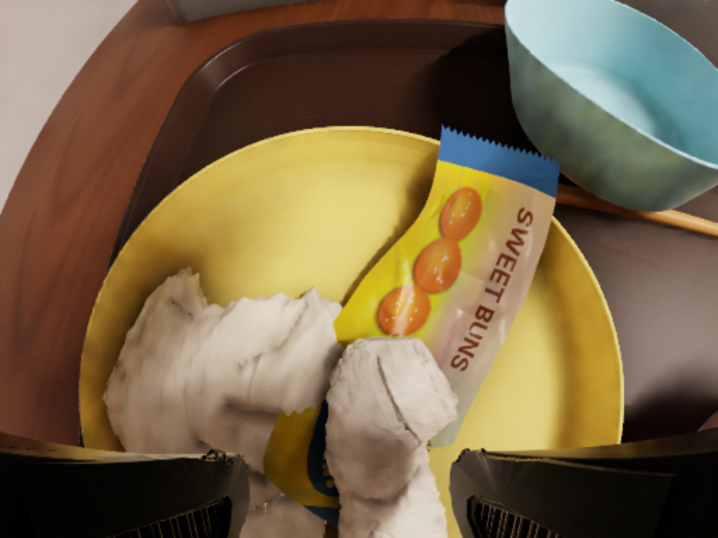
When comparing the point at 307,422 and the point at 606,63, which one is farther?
the point at 606,63

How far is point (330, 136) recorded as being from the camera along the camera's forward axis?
0.402 ft

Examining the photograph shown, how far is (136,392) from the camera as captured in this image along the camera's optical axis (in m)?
0.102

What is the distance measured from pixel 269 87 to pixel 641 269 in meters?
0.197

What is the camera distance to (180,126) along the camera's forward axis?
0.155m

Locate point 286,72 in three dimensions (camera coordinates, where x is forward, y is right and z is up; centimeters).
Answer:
(17.0, -3.9, 10.8)

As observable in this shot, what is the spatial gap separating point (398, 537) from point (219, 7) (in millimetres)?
332

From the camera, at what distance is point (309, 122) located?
0.154 meters

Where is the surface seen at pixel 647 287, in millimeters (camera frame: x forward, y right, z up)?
(110, 117, -8)

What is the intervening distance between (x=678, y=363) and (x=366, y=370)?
127mm

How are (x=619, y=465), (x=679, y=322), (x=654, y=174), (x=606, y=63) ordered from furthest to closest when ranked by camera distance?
(x=606, y=63) → (x=679, y=322) → (x=654, y=174) → (x=619, y=465)

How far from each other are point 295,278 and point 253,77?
12.6 centimetres

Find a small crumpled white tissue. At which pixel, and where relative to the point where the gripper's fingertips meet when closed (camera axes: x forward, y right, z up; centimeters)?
(387,432), offset (1.8, 0.8, 0.5)

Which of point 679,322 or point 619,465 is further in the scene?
point 679,322

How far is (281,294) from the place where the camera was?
4.60 inches

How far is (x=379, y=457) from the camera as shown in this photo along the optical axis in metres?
0.085

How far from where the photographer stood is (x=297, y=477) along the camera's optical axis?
0.091 m

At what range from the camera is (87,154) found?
182 millimetres
